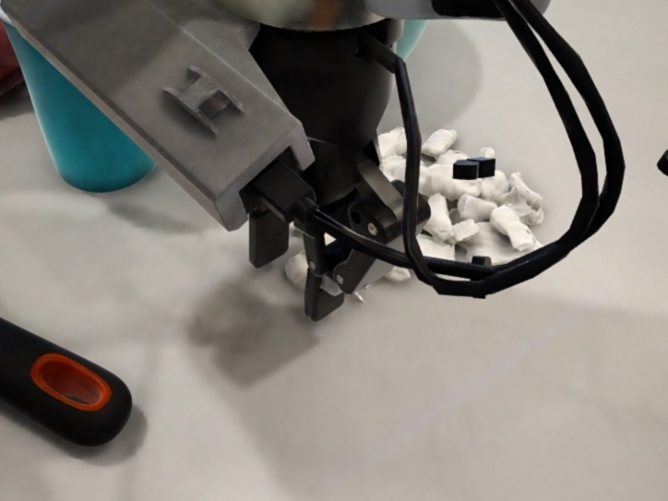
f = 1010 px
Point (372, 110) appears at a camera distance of 0.403 m.
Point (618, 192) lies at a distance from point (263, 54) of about 0.160 m.
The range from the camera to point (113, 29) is 0.349 m.
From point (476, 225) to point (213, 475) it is 0.200 m.
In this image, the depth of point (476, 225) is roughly 0.548 m.
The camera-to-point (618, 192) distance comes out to 0.262 m.
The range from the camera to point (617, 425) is 0.478 m.
